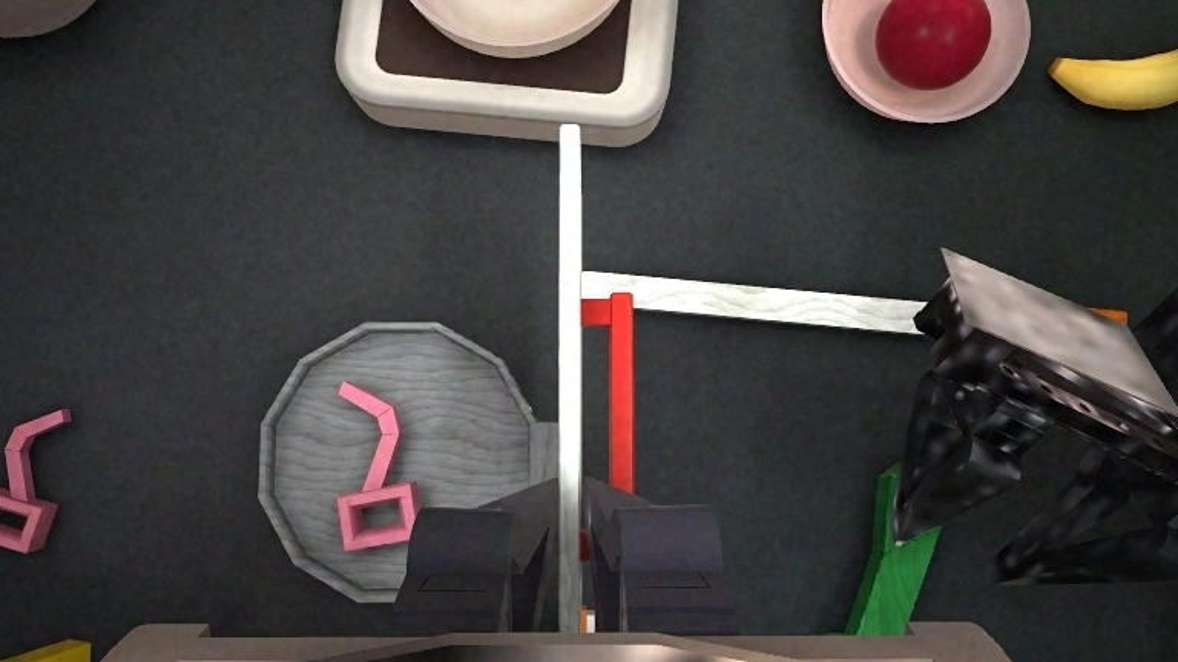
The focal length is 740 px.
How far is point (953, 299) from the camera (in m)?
0.245
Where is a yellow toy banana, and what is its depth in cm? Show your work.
Pixel: (1094, 85)
Edge pixels: (1112, 61), (1115, 108)
Apparent span = sqrt((1115 - 1112)^2 + (108 - 61)^2) = 47 px
Actual span: about 2.3 cm
Distance from the camera = focal length * actual span / apparent span = 740 * 2.3 / 47 = 36.2 cm
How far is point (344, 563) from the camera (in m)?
0.300
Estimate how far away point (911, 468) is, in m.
0.292
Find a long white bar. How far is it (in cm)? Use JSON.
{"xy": [858, 307], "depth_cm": 36.2}
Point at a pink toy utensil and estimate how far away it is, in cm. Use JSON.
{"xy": [385, 419], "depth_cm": 29.6}
